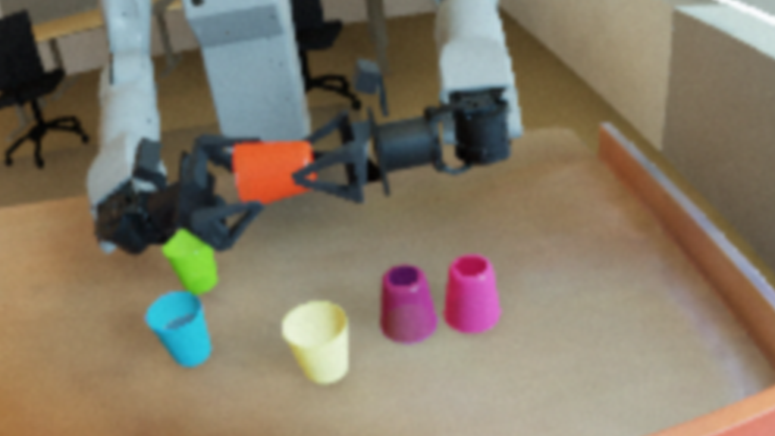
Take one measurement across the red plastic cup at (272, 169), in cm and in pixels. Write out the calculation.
Real span ~ 6.6 cm
Endpoints: (272, 141), (272, 200)
Apparent span = 200 - 141 = 59 px
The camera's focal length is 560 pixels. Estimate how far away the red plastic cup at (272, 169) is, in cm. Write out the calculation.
Depth = focal length * real span / apparent span = 560 * 6.6 / 59 = 62.6 cm
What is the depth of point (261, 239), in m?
0.934
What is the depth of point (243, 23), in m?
1.029
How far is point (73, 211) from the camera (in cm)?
109.0
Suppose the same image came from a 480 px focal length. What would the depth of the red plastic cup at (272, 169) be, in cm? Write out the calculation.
Depth = focal length * real span / apparent span = 480 * 6.6 / 59 = 53.7 cm
